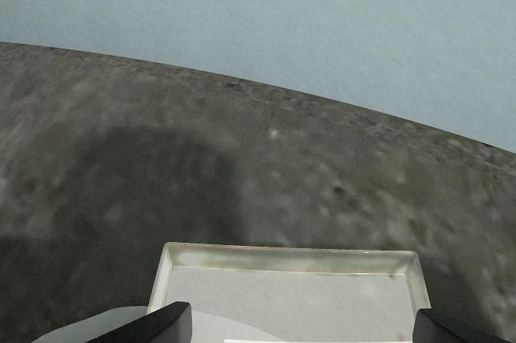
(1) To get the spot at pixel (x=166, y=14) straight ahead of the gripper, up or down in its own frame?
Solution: up
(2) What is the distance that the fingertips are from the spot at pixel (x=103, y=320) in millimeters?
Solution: 67 millimeters
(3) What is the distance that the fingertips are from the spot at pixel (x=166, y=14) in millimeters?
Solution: 221 millimeters
